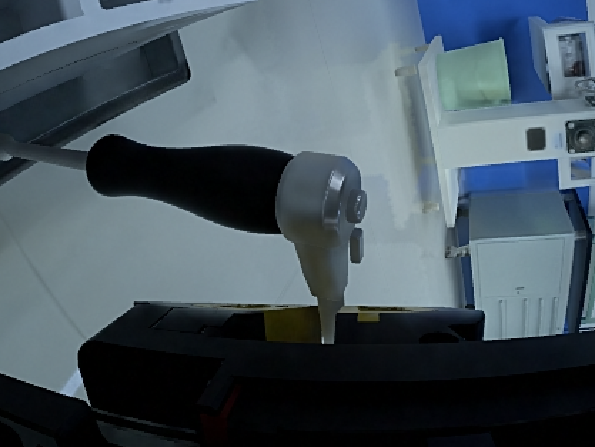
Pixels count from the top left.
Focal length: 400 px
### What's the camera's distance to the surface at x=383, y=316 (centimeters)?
6.5cm

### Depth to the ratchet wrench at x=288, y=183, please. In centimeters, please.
8.6cm

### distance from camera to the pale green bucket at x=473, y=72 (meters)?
1.491m

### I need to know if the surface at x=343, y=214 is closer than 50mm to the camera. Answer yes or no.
No

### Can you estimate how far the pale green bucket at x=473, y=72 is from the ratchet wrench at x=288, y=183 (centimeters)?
169.9cm

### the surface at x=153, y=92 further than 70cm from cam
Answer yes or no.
No

